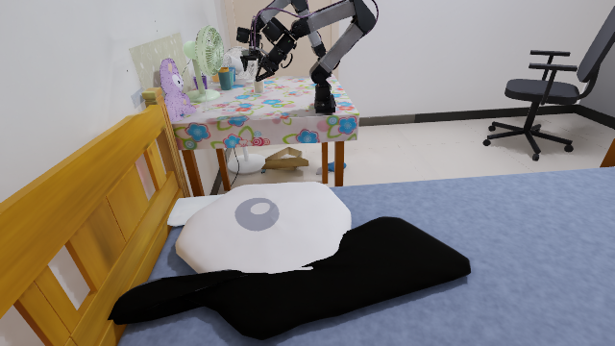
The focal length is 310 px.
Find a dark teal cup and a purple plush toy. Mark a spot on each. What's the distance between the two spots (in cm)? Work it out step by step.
Dark teal cup: pixel (227, 78), depth ≈ 163.6 cm
Purple plush toy: pixel (172, 101), depth ≈ 126.0 cm
Gap in the image plane ≈ 24.4 cm
Depth gap = 163.6 − 126.0 = 37.6 cm
Distance = √(gap in the image plane² + depth gap²) = √(24.4² + 37.6²) = 44.8 cm
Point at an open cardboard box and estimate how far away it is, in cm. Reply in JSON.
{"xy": [282, 165], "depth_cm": 225.0}
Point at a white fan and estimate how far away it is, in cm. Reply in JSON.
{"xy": [255, 163], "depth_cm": 241.2}
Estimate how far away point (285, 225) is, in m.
0.995
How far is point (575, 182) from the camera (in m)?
1.314
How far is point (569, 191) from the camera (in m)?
1.255
